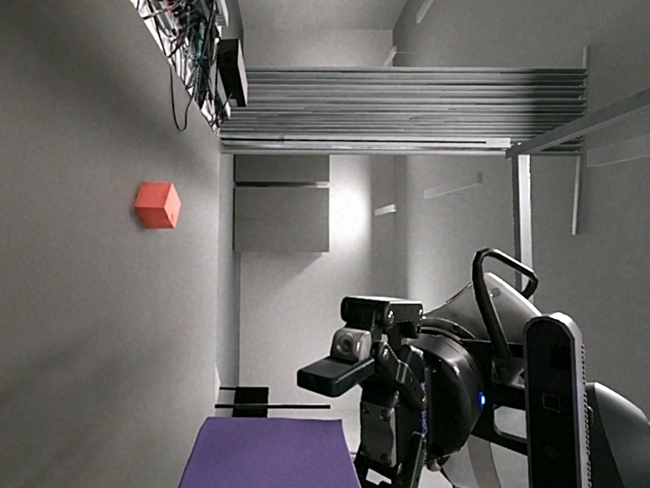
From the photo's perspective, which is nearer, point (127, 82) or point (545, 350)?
point (545, 350)

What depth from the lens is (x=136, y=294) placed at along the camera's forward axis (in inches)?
22.57

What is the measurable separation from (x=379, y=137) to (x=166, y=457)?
1.219 m

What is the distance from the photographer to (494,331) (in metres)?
0.239

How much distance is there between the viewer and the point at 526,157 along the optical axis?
1.398m

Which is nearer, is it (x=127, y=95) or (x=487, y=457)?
(x=487, y=457)

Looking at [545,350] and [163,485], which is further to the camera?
[163,485]

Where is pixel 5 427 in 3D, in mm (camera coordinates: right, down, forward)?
(-302, 169, 297)

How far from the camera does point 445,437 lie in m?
0.237

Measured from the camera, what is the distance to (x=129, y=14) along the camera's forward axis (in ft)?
1.669

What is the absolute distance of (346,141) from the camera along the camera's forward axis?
1354 mm

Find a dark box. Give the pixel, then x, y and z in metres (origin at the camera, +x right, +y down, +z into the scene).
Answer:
(232, 67), at (-0.312, -0.577, 1.060)

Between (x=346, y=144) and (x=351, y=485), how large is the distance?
4.354 feet

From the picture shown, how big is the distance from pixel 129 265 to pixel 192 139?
1.590ft

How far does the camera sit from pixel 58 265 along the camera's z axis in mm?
363

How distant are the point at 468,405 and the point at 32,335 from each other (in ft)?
1.316

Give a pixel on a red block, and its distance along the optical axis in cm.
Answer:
[153,211], 56.4 cm

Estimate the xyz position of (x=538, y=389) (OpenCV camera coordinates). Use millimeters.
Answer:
(124, 85, 231)

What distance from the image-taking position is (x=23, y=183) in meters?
0.306
